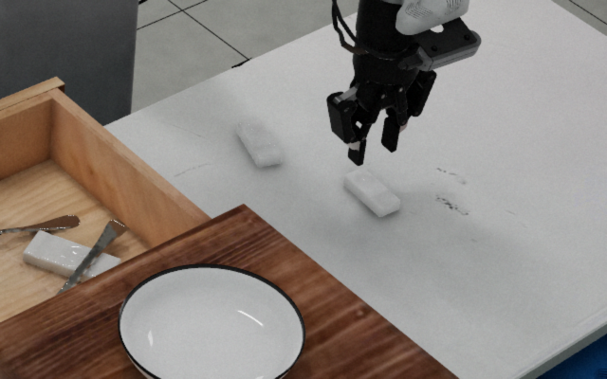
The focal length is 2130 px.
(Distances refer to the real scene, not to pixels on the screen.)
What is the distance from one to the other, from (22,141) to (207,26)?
1.267 metres

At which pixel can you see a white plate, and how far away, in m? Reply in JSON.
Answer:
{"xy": [263, 333], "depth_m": 2.044}

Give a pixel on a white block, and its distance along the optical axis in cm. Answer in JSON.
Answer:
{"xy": [43, 255], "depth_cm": 224.0}

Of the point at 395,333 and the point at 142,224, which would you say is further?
the point at 142,224

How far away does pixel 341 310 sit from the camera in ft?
6.858

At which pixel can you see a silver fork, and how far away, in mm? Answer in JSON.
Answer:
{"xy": [62, 221], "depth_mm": 2302}

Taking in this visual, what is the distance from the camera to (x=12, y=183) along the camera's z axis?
2.346 metres

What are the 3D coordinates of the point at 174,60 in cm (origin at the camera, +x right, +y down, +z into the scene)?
(-21.1, -21.3, 349.1)

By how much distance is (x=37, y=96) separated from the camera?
7.649ft

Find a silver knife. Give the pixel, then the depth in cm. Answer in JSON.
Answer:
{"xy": [107, 238], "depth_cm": 225.9}

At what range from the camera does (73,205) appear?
2329 millimetres

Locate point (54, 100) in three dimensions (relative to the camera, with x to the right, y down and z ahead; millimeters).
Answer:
(-273, -97, 2332)

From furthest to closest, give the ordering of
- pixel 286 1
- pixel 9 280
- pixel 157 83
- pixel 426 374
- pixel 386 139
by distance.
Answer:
pixel 286 1, pixel 157 83, pixel 386 139, pixel 9 280, pixel 426 374

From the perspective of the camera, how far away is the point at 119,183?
2.290 meters

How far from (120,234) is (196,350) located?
0.284 meters

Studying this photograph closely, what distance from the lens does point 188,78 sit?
136.10 inches

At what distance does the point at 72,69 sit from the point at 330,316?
0.728 meters

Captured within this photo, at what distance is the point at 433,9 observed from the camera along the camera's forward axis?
223.5 centimetres

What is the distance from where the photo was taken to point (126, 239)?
90.35 inches

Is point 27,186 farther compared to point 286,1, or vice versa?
point 286,1

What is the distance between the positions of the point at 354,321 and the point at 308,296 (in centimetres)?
5.5
